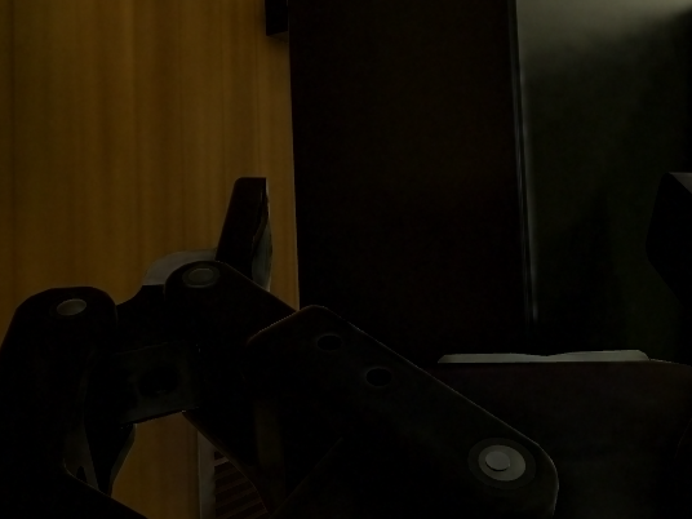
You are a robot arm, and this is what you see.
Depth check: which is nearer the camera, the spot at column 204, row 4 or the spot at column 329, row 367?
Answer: The spot at column 329, row 367
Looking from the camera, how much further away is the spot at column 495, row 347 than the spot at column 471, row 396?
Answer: Approx. 3.5 cm
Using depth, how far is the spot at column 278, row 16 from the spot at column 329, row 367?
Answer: Approx. 74.3 cm
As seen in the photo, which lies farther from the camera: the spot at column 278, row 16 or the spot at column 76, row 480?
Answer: The spot at column 278, row 16
